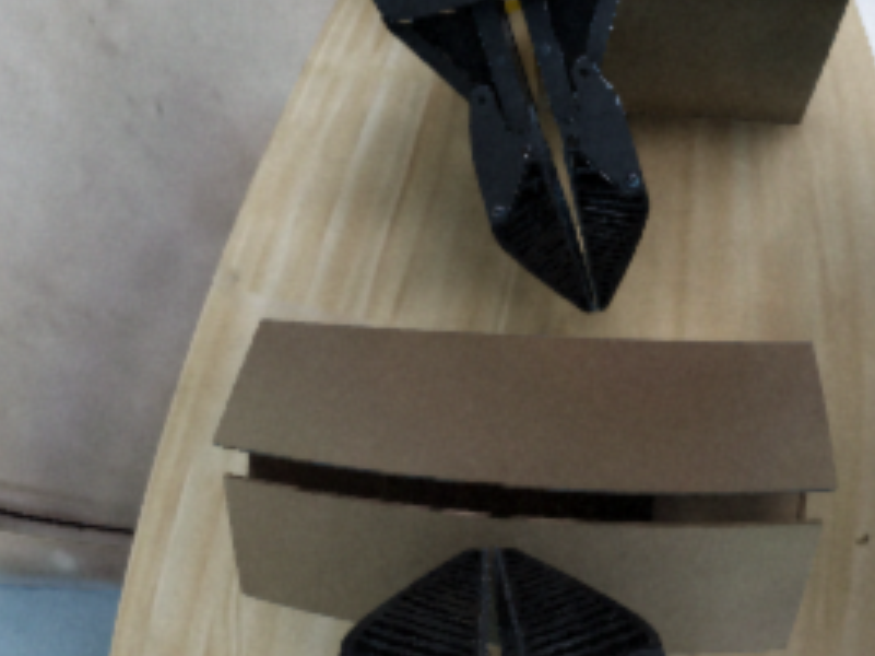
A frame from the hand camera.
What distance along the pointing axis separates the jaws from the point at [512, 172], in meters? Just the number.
0.085
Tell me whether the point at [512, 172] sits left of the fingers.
no
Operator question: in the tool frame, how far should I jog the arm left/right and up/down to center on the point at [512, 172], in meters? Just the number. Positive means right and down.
[0.011, -0.095]
